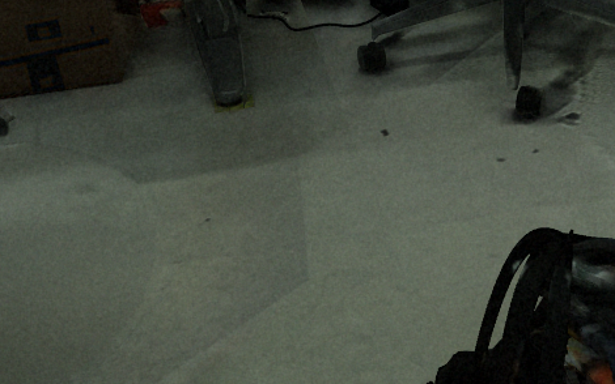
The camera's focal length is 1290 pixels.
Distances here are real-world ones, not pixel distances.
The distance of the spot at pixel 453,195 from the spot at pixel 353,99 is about 0.4 meters.
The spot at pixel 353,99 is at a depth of 2.7 meters.
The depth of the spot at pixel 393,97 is 2.7 meters.
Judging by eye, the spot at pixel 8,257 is 2.3 meters from the camera.
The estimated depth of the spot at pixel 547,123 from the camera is 2.6 meters.
